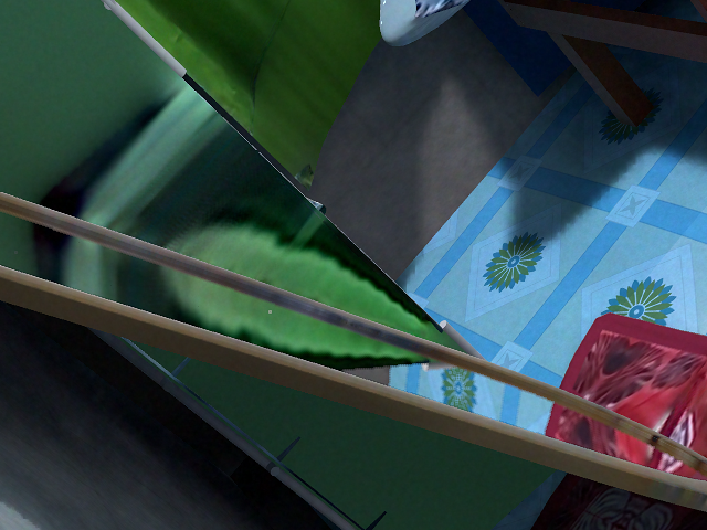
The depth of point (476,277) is 2.16 m.
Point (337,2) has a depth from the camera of 2.05 m.
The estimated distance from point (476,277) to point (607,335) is 0.36 m.
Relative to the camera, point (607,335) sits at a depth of 1.85 m.
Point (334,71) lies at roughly 2.04 m from the camera.
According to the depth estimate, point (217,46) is 1.90 m from the camera.
